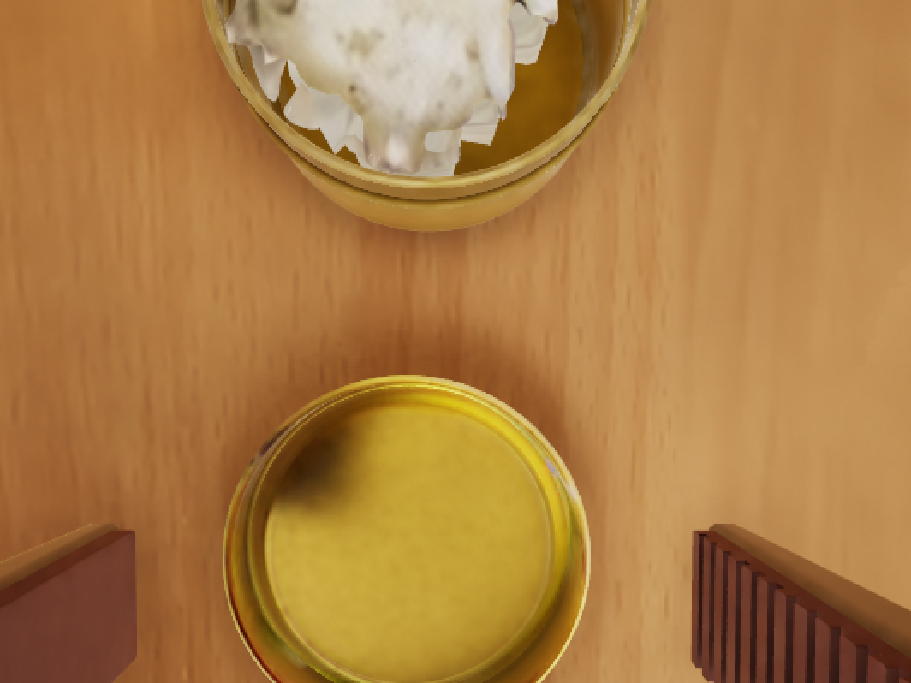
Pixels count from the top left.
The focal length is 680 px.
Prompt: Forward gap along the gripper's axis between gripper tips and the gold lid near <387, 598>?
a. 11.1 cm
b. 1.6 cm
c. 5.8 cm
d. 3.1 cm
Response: b

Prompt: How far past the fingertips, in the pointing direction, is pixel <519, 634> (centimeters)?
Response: 1.6 cm

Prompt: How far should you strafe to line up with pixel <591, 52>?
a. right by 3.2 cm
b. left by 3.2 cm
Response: a

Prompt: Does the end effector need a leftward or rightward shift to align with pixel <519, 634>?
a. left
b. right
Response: b

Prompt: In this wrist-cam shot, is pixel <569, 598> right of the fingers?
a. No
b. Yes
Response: b

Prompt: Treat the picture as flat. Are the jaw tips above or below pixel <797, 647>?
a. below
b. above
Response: b

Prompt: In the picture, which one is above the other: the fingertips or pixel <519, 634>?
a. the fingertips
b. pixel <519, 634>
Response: a

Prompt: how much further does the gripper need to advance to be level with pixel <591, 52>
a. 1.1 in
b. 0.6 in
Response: b

